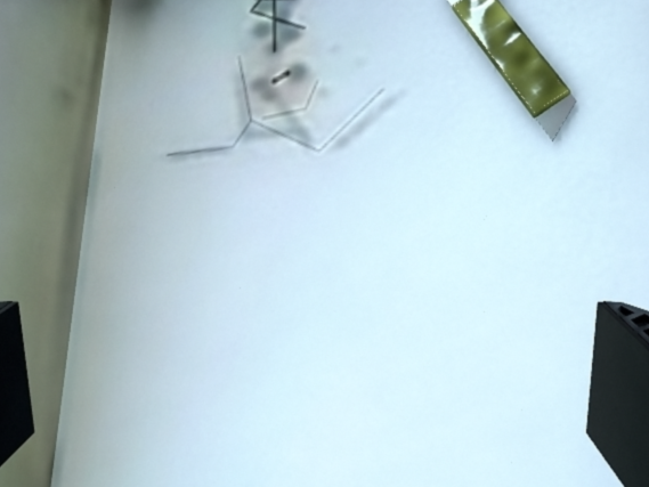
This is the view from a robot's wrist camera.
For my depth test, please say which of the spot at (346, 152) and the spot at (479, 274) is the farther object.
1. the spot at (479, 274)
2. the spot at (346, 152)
2.
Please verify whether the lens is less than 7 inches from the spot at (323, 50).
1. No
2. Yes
1.
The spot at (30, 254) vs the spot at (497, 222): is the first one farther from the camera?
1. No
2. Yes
2.
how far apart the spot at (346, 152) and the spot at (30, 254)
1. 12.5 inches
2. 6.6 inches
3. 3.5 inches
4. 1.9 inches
2.
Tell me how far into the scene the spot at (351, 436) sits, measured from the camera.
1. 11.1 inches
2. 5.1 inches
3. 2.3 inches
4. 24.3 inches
1.
